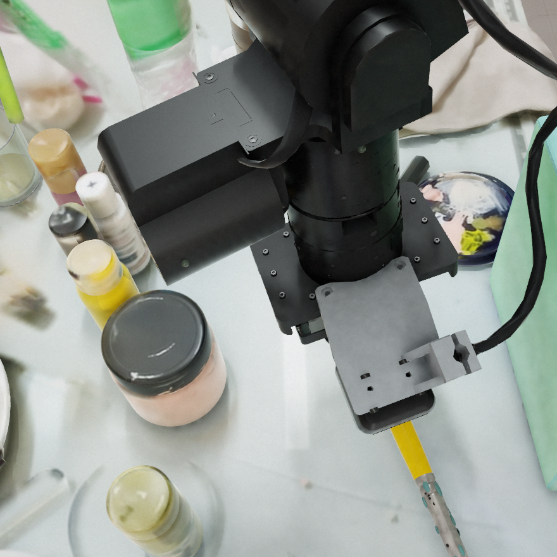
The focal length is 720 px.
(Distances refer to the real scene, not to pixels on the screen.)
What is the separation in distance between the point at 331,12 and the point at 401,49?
0.03 m

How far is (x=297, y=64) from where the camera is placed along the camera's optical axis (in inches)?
9.48

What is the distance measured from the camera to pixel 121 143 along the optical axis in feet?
0.93

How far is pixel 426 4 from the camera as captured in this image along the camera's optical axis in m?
0.25

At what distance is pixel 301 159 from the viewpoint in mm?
308

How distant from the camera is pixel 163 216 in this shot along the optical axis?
0.29m

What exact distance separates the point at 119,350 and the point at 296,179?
185 millimetres

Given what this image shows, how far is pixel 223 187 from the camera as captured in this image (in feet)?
0.96

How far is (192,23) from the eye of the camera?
547mm

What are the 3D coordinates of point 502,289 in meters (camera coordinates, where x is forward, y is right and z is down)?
(0.492, 0.153, 0.008)

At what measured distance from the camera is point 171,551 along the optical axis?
0.41 meters

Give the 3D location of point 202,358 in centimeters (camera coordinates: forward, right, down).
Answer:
(44.4, -4.7, 4.9)

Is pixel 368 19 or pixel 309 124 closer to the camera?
pixel 368 19

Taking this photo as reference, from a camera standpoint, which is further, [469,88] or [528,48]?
[469,88]

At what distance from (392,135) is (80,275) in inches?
8.77

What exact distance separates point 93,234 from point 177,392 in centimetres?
12.5

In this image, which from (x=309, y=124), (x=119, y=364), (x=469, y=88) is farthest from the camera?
(x=469, y=88)

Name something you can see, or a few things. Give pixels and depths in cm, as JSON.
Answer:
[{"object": "yellow handled paintbrush", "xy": [457, 549], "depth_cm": 39.4}]
